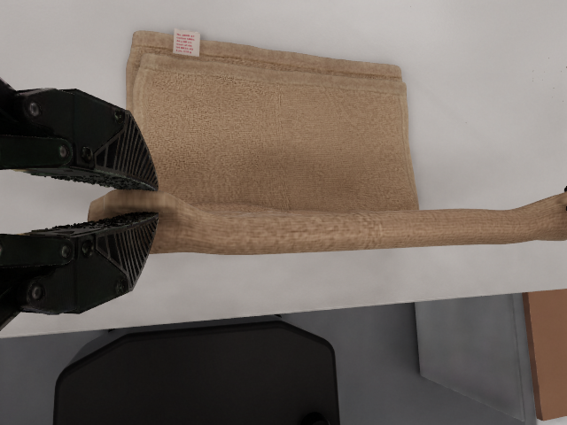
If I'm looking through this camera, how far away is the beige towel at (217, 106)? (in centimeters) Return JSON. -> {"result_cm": 43.2}
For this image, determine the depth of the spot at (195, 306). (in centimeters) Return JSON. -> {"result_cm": 41.6}
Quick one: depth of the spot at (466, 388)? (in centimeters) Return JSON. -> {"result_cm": 115.4}
